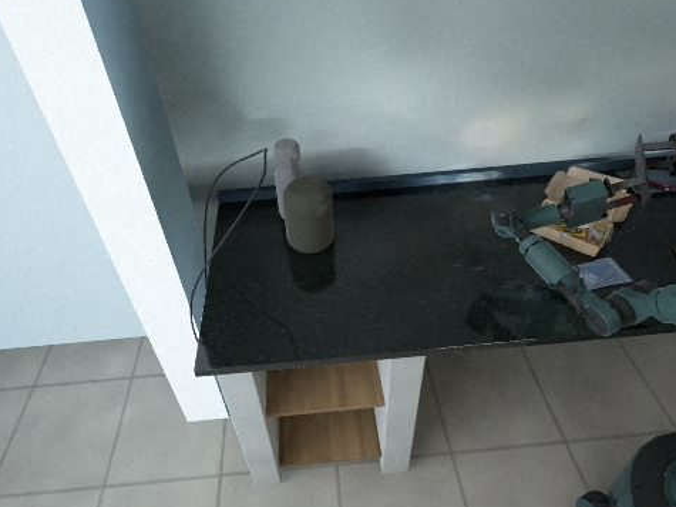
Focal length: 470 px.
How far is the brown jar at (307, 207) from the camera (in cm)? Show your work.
Real size ≈ 20.6 cm
Edge pixels: (304, 176), (313, 251)
Size in pixels = √((313 − 304)² + (251 − 176)²) = 76 px
Depth = focal length × real size / size in pixels = 470 × 20.6 / 76 = 127.4 cm
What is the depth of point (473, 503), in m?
1.50
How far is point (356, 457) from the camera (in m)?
1.54
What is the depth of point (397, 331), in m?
1.07
